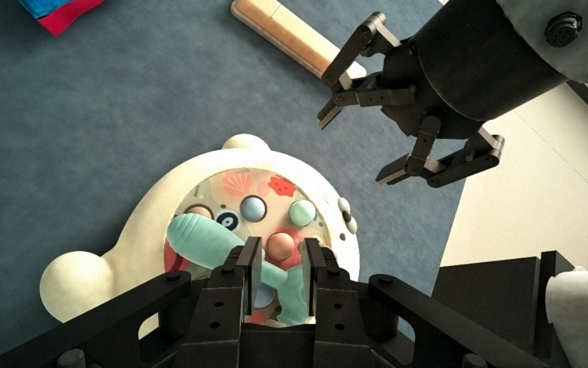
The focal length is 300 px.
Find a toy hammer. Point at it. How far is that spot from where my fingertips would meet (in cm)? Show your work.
Where the fingertips would meet: pixel (282, 260), depth: about 15.1 cm
Toy hammer: pixel (186, 229), depth: about 19.1 cm
Ahead = object depth - fingertip depth = 19.1 - 15.1 = 4.0 cm
Right of the fingertips: about -6.3 cm
Down from the fingertips: about -1.0 cm
Total distance = sqrt(ahead^2 + right^2 + down^2) = sqrt(4.0^2 + (-6.3)^2 + (-1.0)^2) = 7.5 cm
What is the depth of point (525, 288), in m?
0.458
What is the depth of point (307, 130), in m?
0.366
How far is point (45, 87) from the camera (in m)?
0.261
